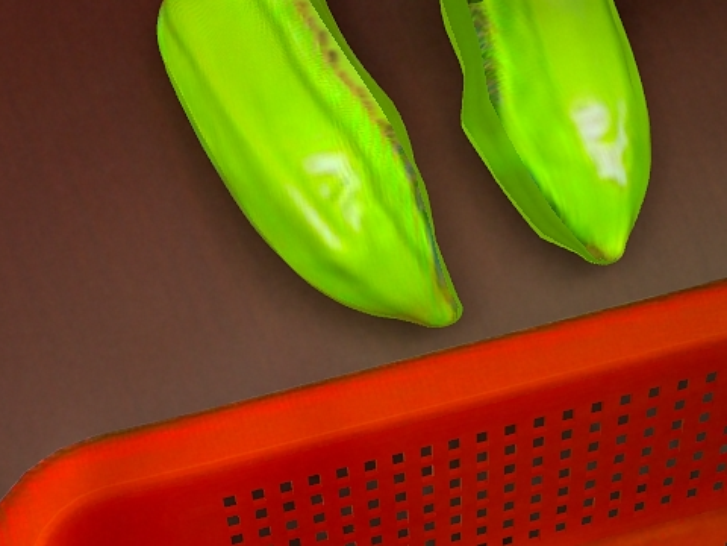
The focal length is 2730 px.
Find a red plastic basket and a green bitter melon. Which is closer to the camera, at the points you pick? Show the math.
Red plastic basket: pixel (461, 392), depth ~ 68.6 cm
Green bitter melon: pixel (288, 111), depth ~ 77.0 cm
Depths: 68.6 < 77.0
Answer: red plastic basket
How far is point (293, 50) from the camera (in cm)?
77.7
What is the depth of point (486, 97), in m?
0.782
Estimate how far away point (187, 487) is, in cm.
68.6
